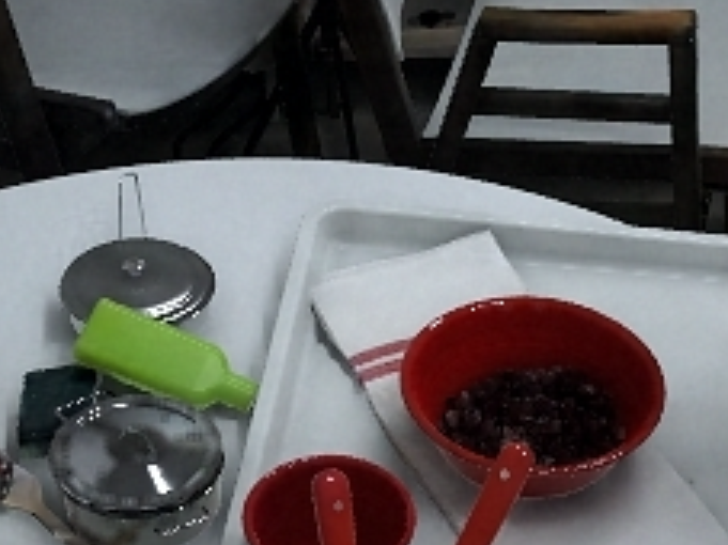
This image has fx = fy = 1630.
Tell me the distance from the viewpoint to the spot at pixel (370, 62). A rough figure will do.
Answer:
Close to 187 cm.
Tell me the distance from the viewpoint to the chair near (517, 104). A rough figure will do.
Answer:
Close to 182 cm.
Tell me the distance from the viewpoint to the red bowl near (604, 347). A rough figure will do.
Answer:
Close to 105 cm.
Tell me the distance from the viewpoint to the spot at pixel (492, 197). A rough figure will do.
Answer:
Close to 127 cm.
Tell me the distance from the viewpoint to the green bottle near (117, 347). A rough figure will do.
Answer:
Close to 106 cm.
Tell me the distance from the viewpoint to the spot at pixel (501, 36). A rough figure will do.
Answer:
Close to 177 cm.
